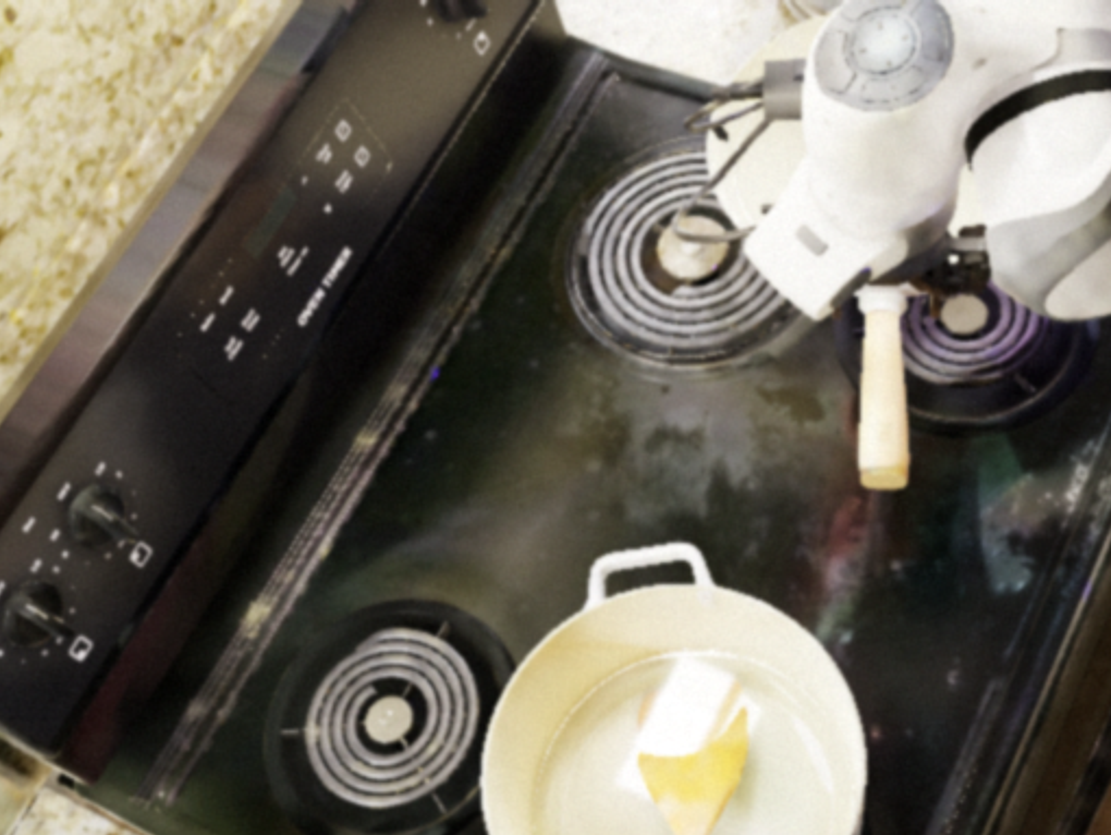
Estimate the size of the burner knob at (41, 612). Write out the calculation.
True size: about 4.0 cm
Opposite edges: (2, 619), (64, 608)
Apparent size = sqrt((64 - 2)^2 + (619 - 608)^2) = 63 px
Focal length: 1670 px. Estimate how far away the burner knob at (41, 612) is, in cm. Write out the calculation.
Depth = focal length * true size / apparent size = 1670 * 4.0 / 63 = 106.0 cm
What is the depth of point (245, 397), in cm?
117.3
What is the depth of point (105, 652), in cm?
112.0
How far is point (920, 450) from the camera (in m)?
1.25
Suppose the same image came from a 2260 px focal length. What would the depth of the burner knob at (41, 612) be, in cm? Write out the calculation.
Depth = focal length * true size / apparent size = 2260 * 4.0 / 63 = 143.5 cm
